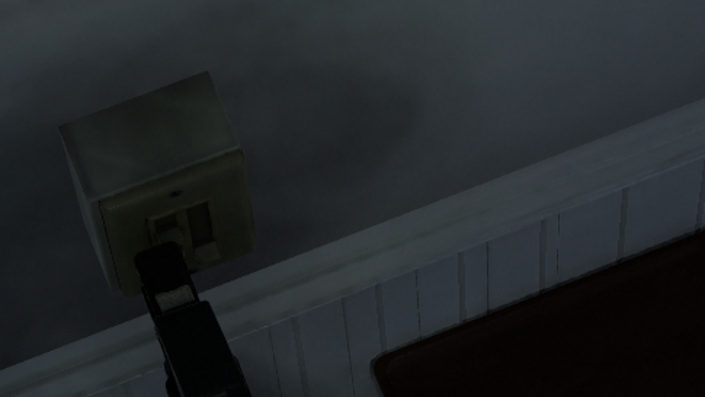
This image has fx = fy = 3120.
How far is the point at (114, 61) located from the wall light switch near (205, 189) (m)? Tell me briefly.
0.08 m or so.
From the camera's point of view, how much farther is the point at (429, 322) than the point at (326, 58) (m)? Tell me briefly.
By about 0.35 m.
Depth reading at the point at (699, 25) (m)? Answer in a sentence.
I'd estimate 1.64 m.
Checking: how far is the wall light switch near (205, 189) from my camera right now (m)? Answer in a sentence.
It's roughly 1.46 m from the lens.
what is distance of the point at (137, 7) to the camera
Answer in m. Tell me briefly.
1.39 m.
